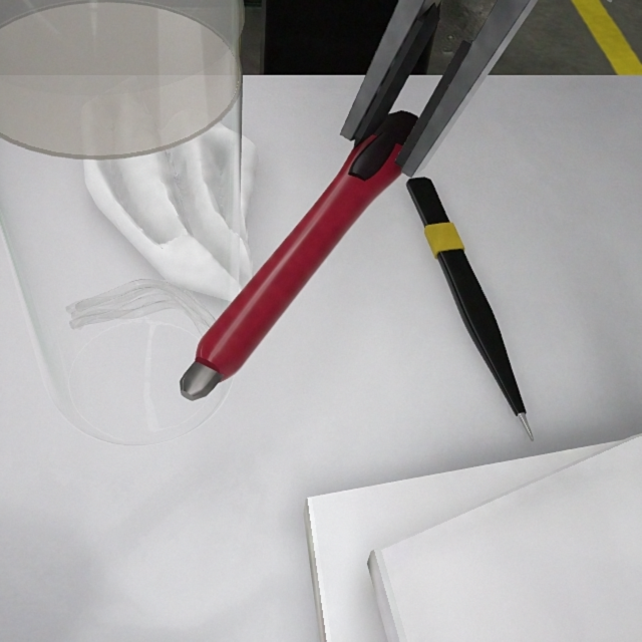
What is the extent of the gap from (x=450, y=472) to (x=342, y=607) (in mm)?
54

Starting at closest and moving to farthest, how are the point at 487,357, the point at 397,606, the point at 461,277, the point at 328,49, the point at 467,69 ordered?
1. the point at 397,606
2. the point at 467,69
3. the point at 487,357
4. the point at 461,277
5. the point at 328,49

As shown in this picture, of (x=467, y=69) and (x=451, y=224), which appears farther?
(x=451, y=224)

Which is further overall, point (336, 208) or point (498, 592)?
point (336, 208)

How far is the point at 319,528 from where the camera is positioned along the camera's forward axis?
0.768 ft

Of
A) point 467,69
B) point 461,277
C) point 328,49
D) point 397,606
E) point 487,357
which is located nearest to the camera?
point 397,606

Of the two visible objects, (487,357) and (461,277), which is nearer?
(487,357)

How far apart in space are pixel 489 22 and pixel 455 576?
15.2 centimetres

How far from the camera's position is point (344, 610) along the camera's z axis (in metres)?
0.219

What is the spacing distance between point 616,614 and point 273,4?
553mm

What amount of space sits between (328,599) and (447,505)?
0.046 metres

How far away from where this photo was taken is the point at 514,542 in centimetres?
21.9

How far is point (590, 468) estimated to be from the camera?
0.775 feet

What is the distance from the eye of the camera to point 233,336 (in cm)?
21.3

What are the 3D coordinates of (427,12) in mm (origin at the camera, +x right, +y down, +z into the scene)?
(31, -91, 244)

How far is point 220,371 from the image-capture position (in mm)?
209

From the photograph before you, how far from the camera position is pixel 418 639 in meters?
0.201

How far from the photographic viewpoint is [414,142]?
0.251 metres

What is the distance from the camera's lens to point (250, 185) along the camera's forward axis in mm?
336

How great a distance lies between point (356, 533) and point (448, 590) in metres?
0.034

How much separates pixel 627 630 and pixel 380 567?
63 millimetres

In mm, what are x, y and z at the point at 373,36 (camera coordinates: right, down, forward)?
(42, -229, 667)

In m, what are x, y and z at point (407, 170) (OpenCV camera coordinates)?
(0.027, -0.046, 0.254)
